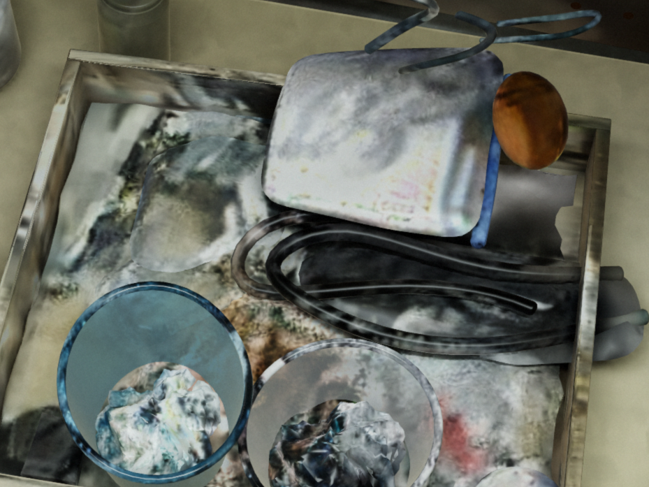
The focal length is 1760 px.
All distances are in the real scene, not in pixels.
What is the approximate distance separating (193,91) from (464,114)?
0.404 ft

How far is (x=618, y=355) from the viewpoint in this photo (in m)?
0.725

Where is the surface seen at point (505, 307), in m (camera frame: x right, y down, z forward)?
(0.075, 0.027, 0.731)

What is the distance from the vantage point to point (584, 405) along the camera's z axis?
69.0cm

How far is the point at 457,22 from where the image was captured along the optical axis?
91.2 cm

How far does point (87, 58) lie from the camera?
0.776 metres

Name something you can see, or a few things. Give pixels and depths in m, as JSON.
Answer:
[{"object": "clear pot", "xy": [359, 478], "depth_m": 0.691}, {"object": "blue cup", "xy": [136, 319], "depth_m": 0.702}]

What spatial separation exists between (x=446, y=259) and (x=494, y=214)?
0.153ft

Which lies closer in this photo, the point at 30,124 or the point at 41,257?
the point at 41,257

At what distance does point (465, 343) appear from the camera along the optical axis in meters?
0.717

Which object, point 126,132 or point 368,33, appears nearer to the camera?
point 126,132

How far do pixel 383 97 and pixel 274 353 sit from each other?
0.399 ft

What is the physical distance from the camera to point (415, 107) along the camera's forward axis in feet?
2.463

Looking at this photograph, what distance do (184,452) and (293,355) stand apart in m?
0.059

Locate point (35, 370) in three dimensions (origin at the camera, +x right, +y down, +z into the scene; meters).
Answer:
(-0.119, 0.052, 0.724)

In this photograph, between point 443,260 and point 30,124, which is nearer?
point 443,260

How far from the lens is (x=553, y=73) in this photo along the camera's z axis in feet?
2.715

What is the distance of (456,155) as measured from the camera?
742mm
